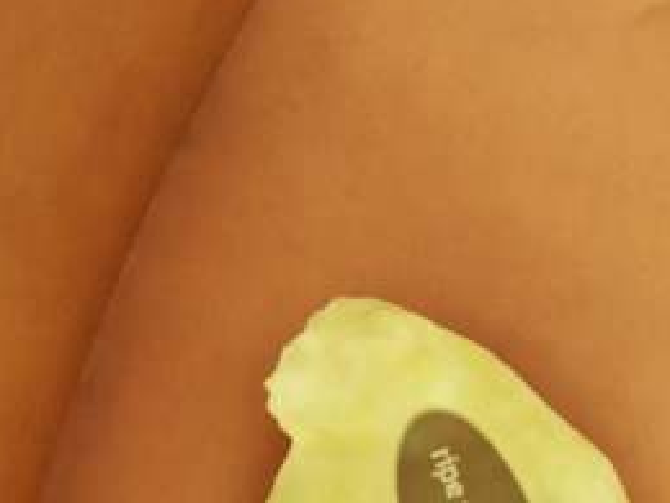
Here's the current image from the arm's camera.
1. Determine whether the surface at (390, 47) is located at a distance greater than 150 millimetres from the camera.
yes
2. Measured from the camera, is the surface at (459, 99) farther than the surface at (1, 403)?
yes
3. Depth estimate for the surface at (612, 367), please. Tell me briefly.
158 millimetres from the camera.
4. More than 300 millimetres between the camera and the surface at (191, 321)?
no
